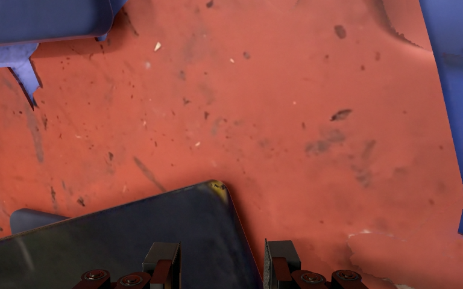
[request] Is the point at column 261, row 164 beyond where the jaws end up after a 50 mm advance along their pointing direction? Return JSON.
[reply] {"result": false}
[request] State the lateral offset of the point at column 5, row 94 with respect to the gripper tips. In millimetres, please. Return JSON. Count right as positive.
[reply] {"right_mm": -111}
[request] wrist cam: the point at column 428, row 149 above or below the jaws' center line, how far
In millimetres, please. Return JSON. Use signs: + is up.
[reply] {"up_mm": 37}
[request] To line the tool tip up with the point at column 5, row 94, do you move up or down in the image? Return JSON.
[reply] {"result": "up"}
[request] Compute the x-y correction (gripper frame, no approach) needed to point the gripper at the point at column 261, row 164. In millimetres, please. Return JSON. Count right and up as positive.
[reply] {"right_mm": 15, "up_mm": 27}
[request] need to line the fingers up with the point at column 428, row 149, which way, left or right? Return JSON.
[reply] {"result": "right"}
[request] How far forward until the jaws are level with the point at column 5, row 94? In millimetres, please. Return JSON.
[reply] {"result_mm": 83}
